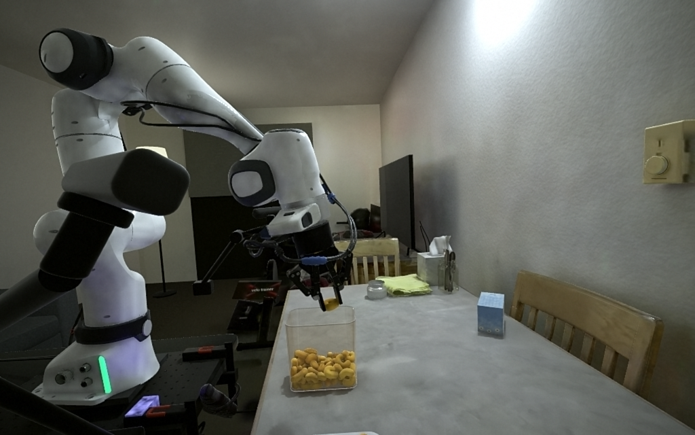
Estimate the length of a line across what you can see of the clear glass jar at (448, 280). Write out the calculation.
Physical size ≈ 13.1 cm
Edge pixels: (448, 261), (448, 293)
Size in the image = 293 − 261 = 32 px
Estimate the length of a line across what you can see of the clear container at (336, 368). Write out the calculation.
Physical size ≈ 14.8 cm
Edge pixels: (287, 351), (356, 347)
Size in the image = √((356 − 287)² + (351 − 347)²) = 69 px
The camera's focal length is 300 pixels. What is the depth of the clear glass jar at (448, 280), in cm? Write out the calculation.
Distance = focal length × physical size / size in the image = 300 × 13.1 / 32 = 122.8 cm
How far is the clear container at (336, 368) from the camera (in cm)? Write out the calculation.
Distance = focal length × physical size / size in the image = 300 × 14.8 / 69 = 64.3 cm
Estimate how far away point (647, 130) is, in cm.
66.4
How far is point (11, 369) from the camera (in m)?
0.82
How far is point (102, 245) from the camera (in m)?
0.20
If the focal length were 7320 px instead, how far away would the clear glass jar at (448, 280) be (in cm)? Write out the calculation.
Distance = focal length × physical size / size in the image = 7320 × 13.1 / 32 = 2996.6 cm
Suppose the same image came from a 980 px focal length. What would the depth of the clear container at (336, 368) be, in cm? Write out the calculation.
Distance = focal length × physical size / size in the image = 980 × 14.8 / 69 = 210.2 cm
